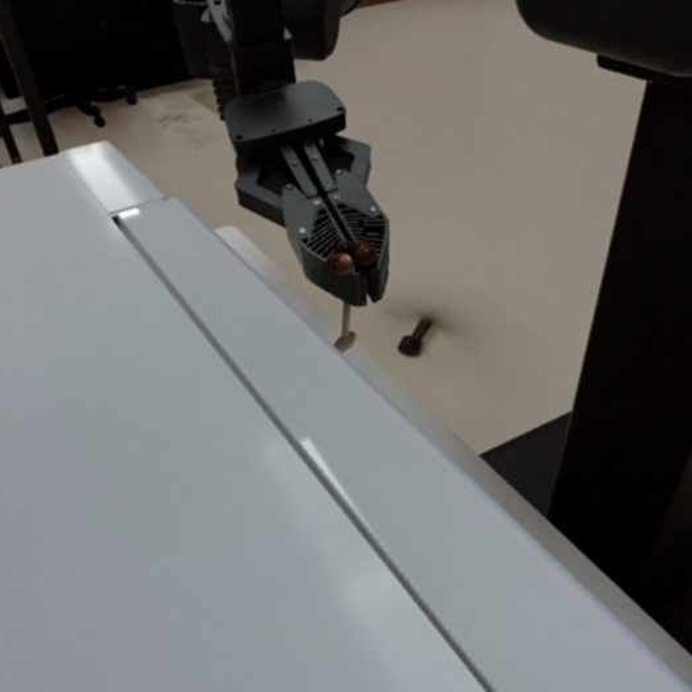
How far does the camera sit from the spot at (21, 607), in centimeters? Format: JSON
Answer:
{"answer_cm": 12.9}
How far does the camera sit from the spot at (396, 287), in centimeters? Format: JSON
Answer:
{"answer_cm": 200.1}
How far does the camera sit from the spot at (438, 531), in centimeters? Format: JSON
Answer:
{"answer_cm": 14.0}
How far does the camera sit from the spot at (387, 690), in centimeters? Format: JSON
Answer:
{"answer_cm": 11.4}
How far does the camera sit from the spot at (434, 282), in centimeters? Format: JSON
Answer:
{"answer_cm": 201.2}
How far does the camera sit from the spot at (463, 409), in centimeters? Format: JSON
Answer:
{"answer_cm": 156.8}
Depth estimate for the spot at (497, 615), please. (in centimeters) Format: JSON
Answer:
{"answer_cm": 12.4}
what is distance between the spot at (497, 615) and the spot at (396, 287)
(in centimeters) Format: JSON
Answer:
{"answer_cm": 189.7}
